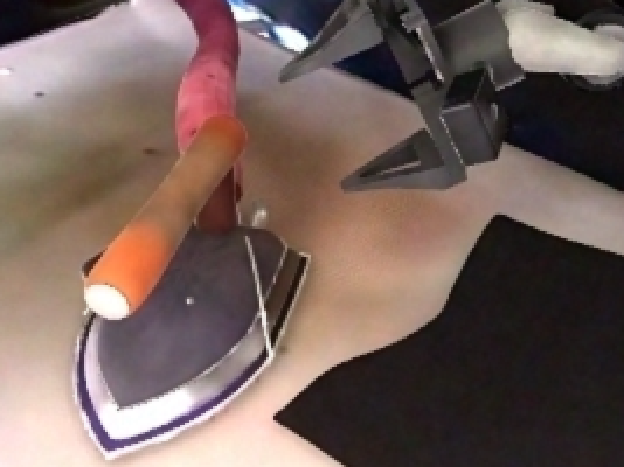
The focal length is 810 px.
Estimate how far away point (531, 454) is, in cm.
55.5
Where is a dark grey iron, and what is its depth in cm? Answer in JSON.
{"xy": [174, 323], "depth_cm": 56.1}
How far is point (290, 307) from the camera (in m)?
0.65
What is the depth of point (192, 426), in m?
0.56
